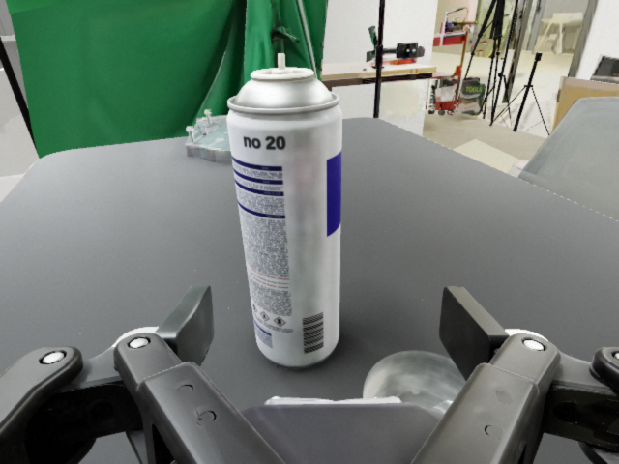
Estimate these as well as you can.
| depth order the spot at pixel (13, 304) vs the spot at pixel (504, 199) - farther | spot at pixel (504, 199) |
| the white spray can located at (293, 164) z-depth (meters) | 0.18 |
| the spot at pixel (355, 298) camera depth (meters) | 0.31 |
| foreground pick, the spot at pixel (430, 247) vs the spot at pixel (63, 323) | spot at pixel (63, 323) |
